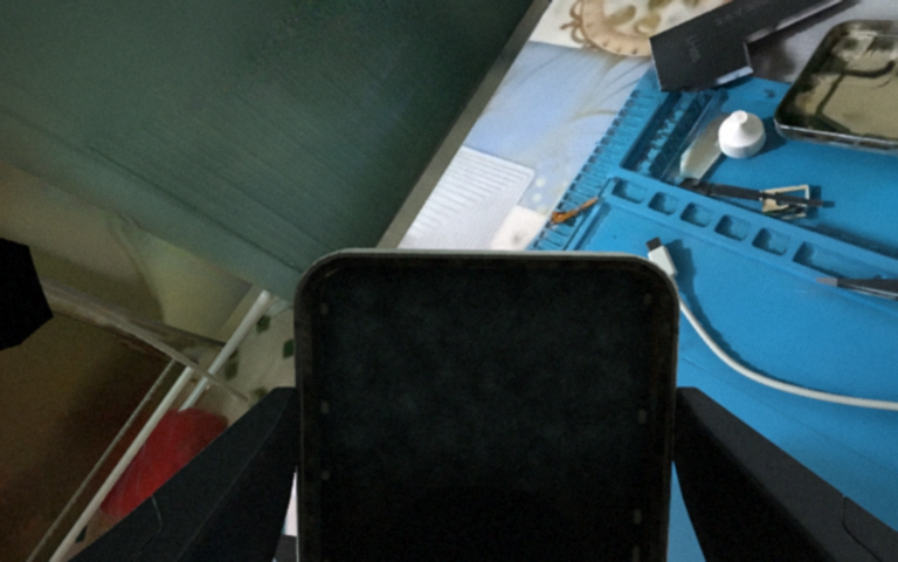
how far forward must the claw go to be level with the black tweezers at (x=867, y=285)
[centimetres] Still 11.9 cm.
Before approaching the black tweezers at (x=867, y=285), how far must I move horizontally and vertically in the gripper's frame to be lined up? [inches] Aligning the claw with the black tweezers at (x=867, y=285) in the gripper frame takes 6.1 in to the right and 1.6 in down.
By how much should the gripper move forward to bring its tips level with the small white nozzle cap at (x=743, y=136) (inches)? It's 7.9 in.
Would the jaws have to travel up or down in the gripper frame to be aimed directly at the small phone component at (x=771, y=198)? In the end effector's frame, pointing straight at the small phone component at (x=771, y=198) requires the gripper to move down.
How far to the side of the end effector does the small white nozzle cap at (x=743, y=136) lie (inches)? About 5.2 in to the right.
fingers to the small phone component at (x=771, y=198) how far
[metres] roughly 0.229 m
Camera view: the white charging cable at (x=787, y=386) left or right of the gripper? Right, that's it.
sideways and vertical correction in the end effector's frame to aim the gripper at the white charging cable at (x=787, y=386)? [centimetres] Move the gripper 12.9 cm to the right and 7.9 cm down.
